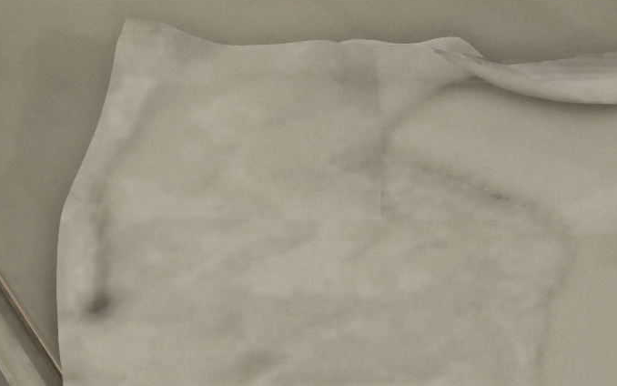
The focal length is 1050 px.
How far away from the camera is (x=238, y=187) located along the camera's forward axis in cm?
16.3

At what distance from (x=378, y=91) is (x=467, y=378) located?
0.158 ft

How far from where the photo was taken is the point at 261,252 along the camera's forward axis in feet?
0.527

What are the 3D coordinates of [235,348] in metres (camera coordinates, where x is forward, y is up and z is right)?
(0.160, -0.023, -0.011)

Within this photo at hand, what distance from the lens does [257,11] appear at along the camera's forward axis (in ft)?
0.705

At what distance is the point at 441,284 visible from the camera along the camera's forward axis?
0.157 m

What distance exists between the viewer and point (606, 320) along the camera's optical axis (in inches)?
6.38

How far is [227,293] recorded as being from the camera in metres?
0.160

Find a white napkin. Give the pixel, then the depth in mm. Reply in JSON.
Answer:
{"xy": [165, 299], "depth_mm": 160}

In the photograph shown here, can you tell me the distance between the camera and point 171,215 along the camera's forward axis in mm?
163

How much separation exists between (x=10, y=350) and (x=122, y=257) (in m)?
0.028

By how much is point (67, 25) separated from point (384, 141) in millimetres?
80

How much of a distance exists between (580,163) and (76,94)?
0.319ft

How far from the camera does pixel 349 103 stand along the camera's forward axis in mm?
174

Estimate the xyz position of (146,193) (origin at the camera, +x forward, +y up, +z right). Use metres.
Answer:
(0.164, 0.000, -0.025)
